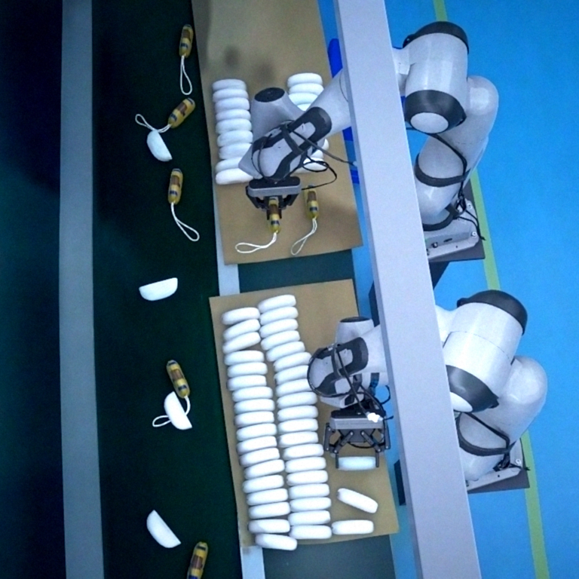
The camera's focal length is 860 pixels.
Tell me the distance from the camera to the spot at (x=172, y=522). Answer in centimetres. Just the number.
Answer: 198
Please tell me the depth of the spot at (x=333, y=446) as seen from the camera. Answer in centimetres. Just the number.
Answer: 195
So how far away from us is the spot at (x=181, y=197) in this picture in centimetres? Just the number.
Answer: 226
distance from camera to the spot at (x=169, y=127) in centimetres? Just the number.
Answer: 232
How far does the spot at (x=325, y=56) sit from the spot at (x=169, y=127) in centimetres? Just the number.
Answer: 48
How far away from the viewer does the spot at (x=165, y=141) sit in centimetres? Just the number.
Answer: 232
What depth would a depth sensor at the camera report for the spot at (x=140, y=68) in centimetres? Just the number.
Answer: 239
Now find how far the spot at (x=333, y=446) is from the spot at (x=165, y=141). Answer in centimetres. Just the number.
Answer: 94
